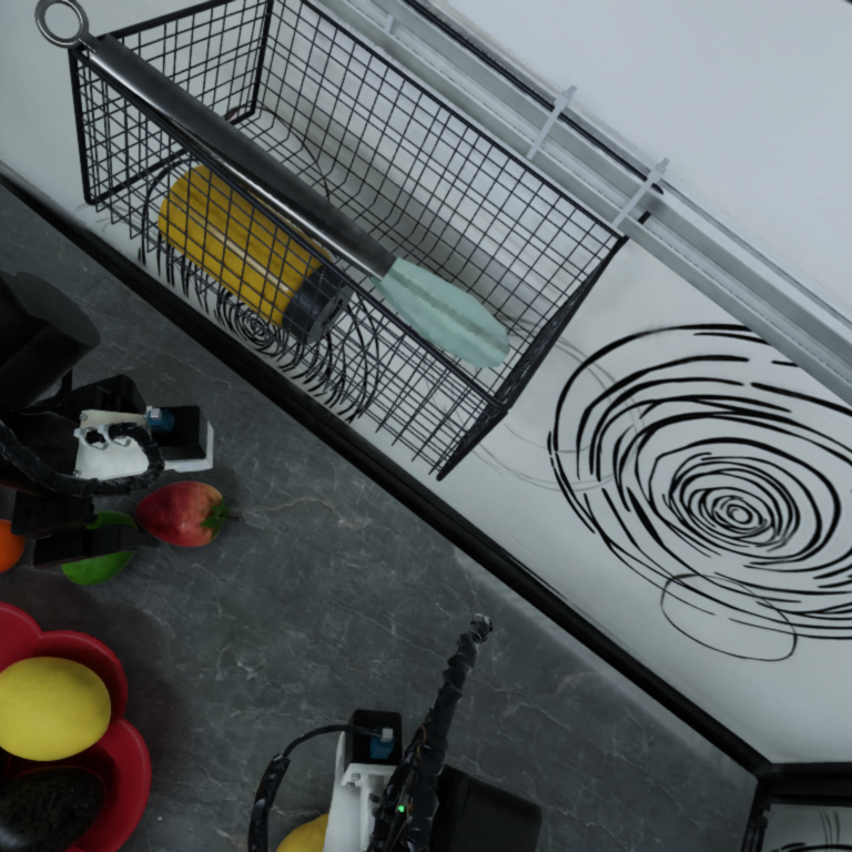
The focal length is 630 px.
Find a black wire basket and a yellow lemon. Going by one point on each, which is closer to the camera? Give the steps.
Black wire basket: pixel (495, 404), depth ≈ 28.9 cm
Yellow lemon: pixel (66, 702), depth ≈ 42.5 cm
Compare the depths: 28.9 < 42.5
Closer: black wire basket
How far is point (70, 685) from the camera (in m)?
0.434
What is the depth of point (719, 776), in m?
0.656
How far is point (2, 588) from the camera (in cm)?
52.0
